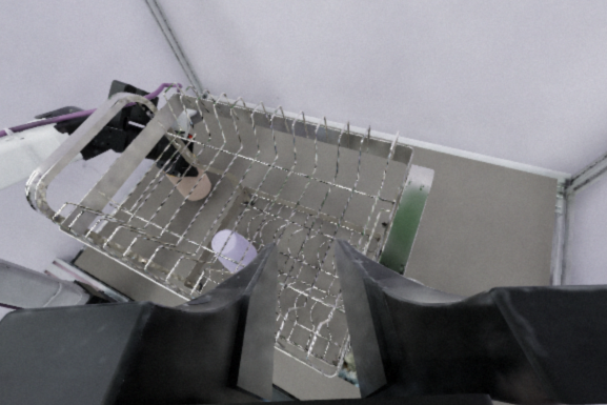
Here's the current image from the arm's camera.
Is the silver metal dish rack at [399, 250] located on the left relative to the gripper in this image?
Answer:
No
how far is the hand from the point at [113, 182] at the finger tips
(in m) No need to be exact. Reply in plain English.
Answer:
Close to 0.34 metres.
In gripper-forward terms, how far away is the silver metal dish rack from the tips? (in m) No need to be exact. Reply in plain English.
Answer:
0.02 metres more.
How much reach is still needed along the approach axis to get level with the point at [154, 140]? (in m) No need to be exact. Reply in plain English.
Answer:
The point at [154, 140] is 0.26 metres ahead.
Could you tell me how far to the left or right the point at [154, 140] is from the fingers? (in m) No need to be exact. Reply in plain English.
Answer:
Should be 0.22 metres left.
